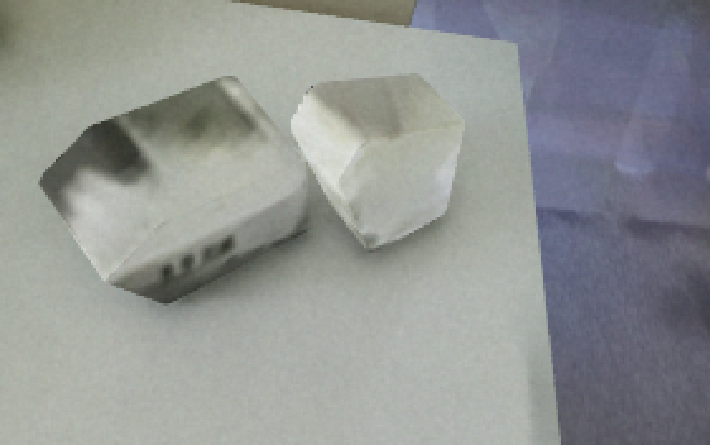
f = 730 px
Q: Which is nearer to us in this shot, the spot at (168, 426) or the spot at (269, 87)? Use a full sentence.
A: Looking at the spot at (168, 426) and the spot at (269, 87), the camera sits closer to the spot at (168, 426).
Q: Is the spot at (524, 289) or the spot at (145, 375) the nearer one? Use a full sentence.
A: Of the spot at (524, 289) and the spot at (145, 375), nearest the camera position is the spot at (145, 375).
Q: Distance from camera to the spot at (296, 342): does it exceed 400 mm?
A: No.
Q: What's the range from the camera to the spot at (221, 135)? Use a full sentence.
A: From the viewpoint of this photo, the spot at (221, 135) is 304 mm away.
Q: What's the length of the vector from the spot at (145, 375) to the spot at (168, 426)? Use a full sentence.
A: As the crow flies, the spot at (145, 375) to the spot at (168, 426) is 24 mm.
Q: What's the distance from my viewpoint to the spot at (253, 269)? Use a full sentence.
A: The depth of the spot at (253, 269) is 345 mm.
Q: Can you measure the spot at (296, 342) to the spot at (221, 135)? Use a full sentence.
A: distance from the spot at (296, 342) to the spot at (221, 135) is roughly 98 mm
